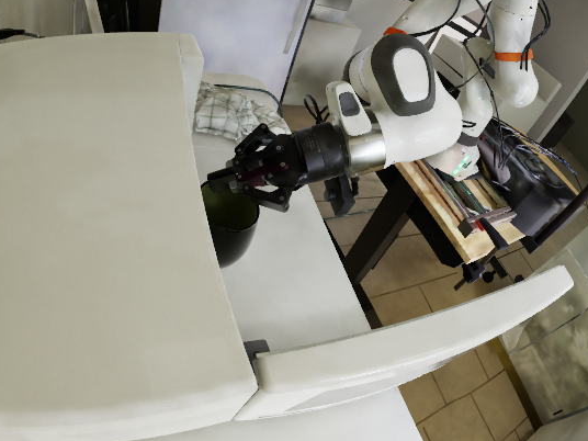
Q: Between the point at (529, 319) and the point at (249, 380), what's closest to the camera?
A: the point at (249, 380)
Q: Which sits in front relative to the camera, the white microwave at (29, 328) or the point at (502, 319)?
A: the white microwave at (29, 328)
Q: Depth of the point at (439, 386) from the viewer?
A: ~1266 millimeters
